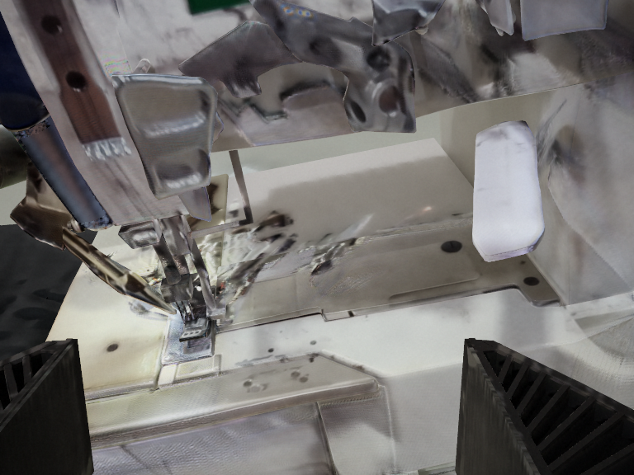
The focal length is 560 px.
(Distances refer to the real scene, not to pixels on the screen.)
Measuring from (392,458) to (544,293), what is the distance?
0.121 m

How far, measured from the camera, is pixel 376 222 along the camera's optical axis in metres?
0.399

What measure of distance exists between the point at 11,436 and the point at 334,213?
0.355 m

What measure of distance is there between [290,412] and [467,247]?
14.6 centimetres

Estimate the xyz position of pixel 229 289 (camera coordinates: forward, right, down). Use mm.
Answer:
(350, -55, 32)

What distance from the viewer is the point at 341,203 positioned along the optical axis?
43.1 cm

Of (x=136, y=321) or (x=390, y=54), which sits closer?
(x=390, y=54)

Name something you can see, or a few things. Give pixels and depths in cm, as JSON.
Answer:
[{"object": "white lever", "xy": [503, 229], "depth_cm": 17.2}]

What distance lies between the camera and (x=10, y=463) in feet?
0.235

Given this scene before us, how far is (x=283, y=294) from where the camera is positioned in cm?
33.5

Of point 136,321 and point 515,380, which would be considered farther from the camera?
point 136,321

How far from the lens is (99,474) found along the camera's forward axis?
0.976 feet

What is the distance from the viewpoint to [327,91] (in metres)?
0.222

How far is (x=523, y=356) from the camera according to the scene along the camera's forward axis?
0.086 metres

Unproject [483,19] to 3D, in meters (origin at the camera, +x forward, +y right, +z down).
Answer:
(0.214, 0.063, -0.083)

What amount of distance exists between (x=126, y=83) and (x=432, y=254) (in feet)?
0.728

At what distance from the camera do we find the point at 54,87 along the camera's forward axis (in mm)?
212
